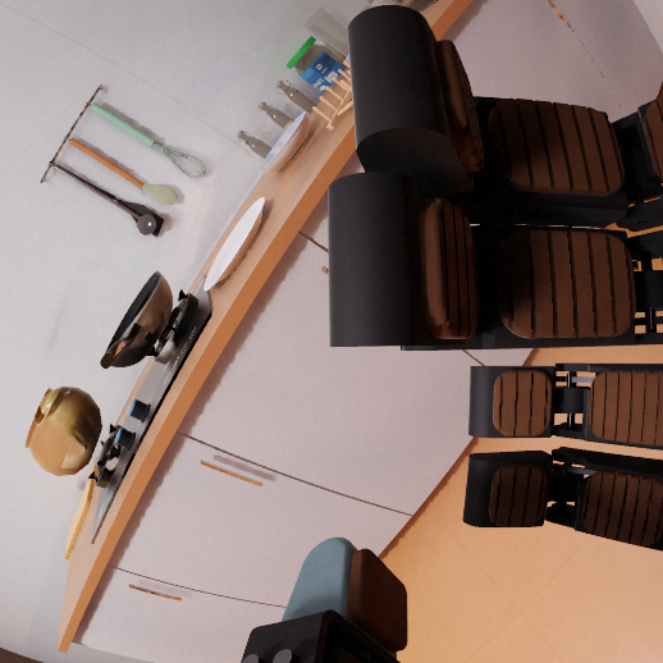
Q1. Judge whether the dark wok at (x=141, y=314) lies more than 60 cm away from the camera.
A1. yes

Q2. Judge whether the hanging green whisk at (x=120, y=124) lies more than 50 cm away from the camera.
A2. yes

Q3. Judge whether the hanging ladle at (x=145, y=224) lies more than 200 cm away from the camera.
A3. no

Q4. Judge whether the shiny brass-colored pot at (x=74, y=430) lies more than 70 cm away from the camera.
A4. yes

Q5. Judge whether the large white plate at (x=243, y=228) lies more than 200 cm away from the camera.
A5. no

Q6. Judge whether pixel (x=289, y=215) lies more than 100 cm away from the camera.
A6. no

